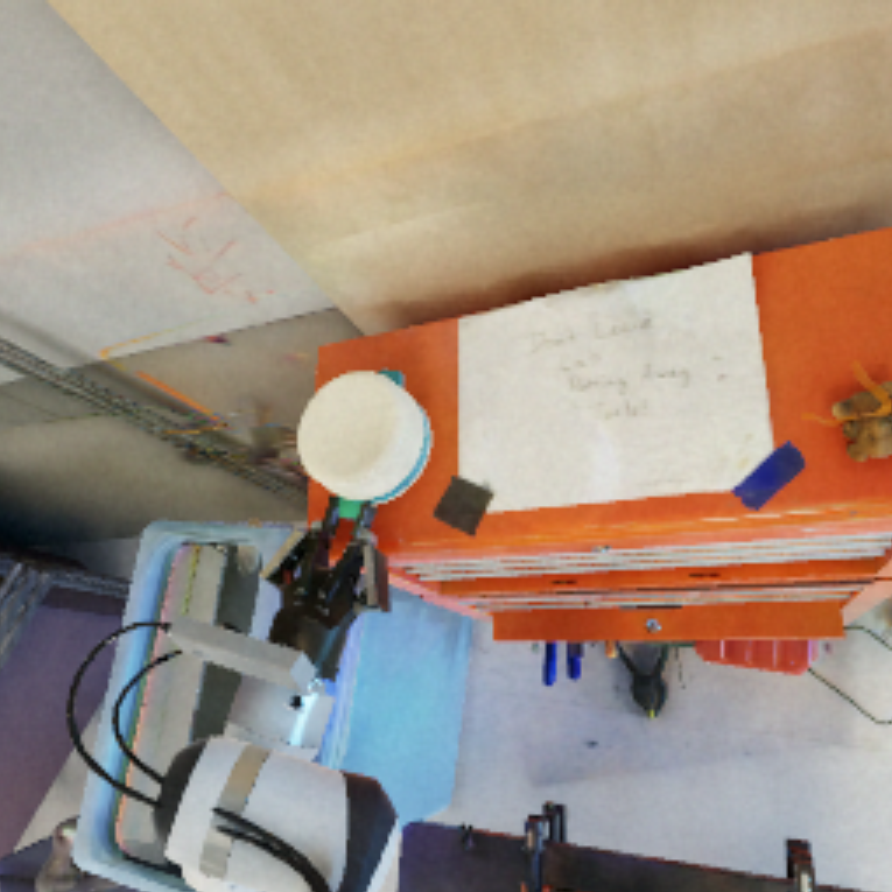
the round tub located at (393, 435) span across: 12.3 centimeters.
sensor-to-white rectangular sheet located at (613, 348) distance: 66.6 centimeters.
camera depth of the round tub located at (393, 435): 64.5 centimeters.
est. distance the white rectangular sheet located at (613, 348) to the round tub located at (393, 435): 22.7 centimeters.
